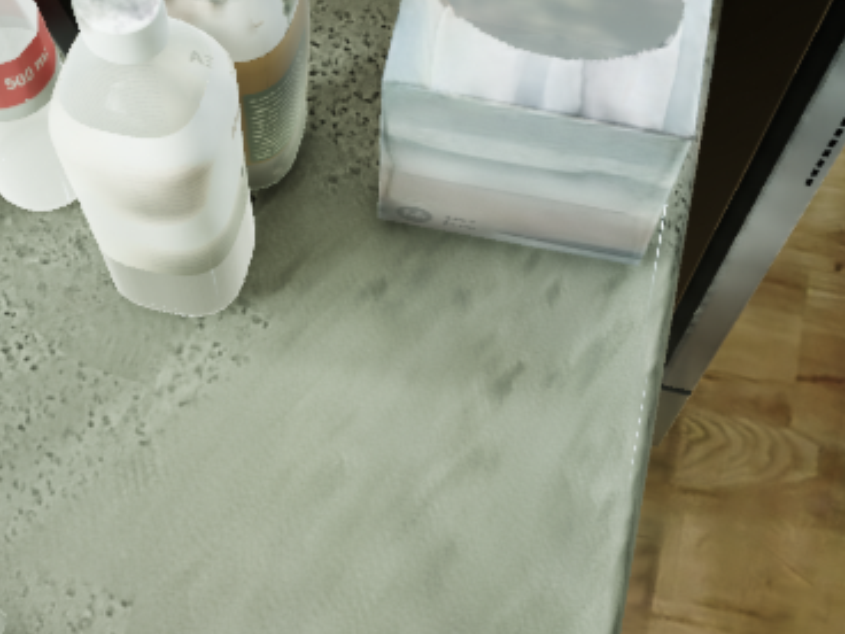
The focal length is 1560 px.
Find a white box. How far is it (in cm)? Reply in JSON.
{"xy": [508, 1], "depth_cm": 60.6}
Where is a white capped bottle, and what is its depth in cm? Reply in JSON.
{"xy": [134, 143], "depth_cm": 51.9}
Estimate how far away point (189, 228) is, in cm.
57.6
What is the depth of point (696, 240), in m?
1.044
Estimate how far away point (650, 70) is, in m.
0.597
